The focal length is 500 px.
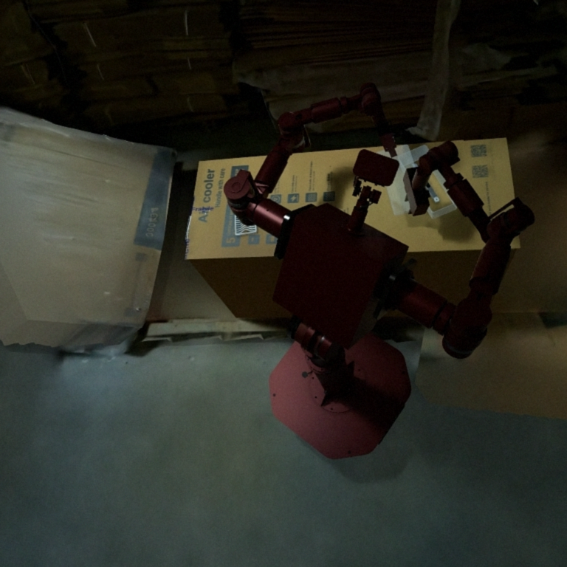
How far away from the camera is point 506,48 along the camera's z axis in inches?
84.30

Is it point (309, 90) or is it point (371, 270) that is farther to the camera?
point (309, 90)

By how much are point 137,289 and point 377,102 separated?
1578 mm

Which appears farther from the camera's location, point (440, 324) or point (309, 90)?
point (309, 90)

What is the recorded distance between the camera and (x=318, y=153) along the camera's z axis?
2.058 meters

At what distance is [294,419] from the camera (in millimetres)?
2199

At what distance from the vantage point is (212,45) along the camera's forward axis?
8.390 ft

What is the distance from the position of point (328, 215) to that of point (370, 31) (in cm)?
120.2

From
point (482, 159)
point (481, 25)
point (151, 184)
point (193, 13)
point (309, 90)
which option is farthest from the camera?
point (151, 184)

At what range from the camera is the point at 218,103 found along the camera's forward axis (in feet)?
10.067

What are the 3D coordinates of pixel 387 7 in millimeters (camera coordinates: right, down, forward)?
(423, -1119, 2026)

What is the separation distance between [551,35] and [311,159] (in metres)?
1.190

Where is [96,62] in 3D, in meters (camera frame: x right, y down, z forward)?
(-1.003, -1.185, 2.685)

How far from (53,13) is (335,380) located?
2162mm

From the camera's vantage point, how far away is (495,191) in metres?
1.829

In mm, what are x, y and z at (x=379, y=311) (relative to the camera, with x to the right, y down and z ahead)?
(256, 74, 1332)

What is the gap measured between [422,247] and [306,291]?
1.879ft

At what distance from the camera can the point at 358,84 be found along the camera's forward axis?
8.296 feet

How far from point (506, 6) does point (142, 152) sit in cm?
197.9

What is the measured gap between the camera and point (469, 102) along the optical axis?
2469 millimetres

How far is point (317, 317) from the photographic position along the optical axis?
4.795 ft

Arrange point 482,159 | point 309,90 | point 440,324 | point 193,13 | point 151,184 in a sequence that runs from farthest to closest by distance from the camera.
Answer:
point 151,184 > point 309,90 > point 193,13 > point 482,159 > point 440,324

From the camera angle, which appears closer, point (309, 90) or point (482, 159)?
point (482, 159)
